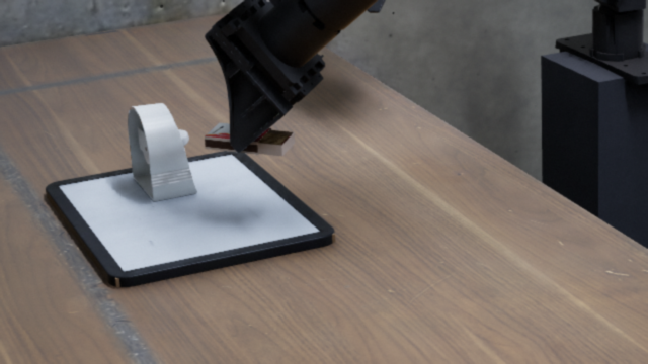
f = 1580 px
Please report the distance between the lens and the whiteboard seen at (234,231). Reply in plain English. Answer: That's 1.47 metres.
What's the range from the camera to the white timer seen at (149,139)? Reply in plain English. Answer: 1.54 metres, roughly.
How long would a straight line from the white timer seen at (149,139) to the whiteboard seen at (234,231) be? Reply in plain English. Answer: That's roughly 0.14 metres.
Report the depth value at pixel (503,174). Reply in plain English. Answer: Close to 1.61 metres.
